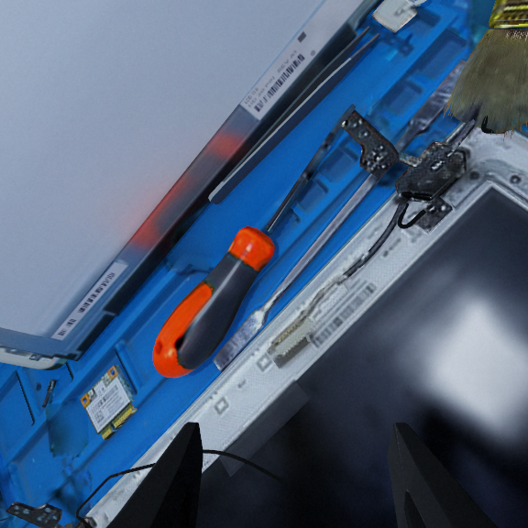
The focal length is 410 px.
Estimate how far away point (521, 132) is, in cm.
14.9
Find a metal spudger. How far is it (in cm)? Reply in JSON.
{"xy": [247, 326], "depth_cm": 18.9}
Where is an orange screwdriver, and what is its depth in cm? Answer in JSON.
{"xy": [222, 294], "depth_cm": 17.9}
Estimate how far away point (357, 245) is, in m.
0.173
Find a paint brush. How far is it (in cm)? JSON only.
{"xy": [523, 89], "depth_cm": 14.2}
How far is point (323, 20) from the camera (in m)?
0.185
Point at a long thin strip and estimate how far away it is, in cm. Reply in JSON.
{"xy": [250, 162], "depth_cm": 20.3}
